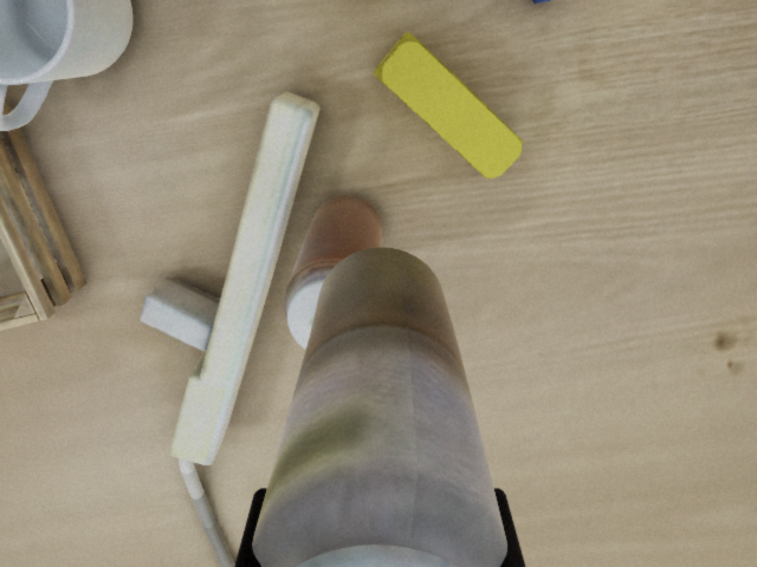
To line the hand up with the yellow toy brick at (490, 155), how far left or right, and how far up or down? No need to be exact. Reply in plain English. The in-plane displacement between the gripper axis and the yellow toy brick at (490, 155) amounts to 0.06 m to the right and 0.04 m up.
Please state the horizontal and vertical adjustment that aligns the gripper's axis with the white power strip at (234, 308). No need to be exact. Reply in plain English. Aligning the claw with the white power strip at (234, 308) in the gripper frame takes 0.09 m to the left and 0.06 m down.
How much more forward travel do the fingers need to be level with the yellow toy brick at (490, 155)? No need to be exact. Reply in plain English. Along the tool axis, the yellow toy brick at (490, 155) sits beyond the tool tip by 0.26 m.
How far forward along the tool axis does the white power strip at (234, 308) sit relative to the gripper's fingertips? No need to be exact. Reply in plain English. For the fingertips to be even with the white power strip at (234, 308), the arm must advance 0.27 m.
